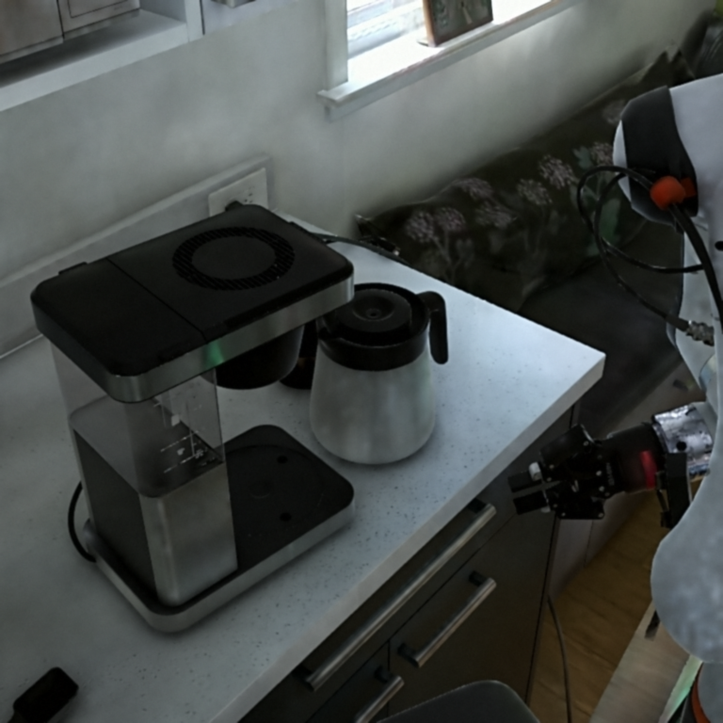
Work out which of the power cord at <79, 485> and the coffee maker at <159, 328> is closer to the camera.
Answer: coffee maker
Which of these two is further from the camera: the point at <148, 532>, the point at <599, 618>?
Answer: point at <599, 618>
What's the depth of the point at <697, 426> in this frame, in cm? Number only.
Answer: 114.0
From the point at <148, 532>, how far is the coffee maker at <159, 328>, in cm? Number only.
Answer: 20.9
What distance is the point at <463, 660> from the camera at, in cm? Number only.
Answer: 150.3
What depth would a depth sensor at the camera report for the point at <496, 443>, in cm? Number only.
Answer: 125.3
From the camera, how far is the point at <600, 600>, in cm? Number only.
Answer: 221.2
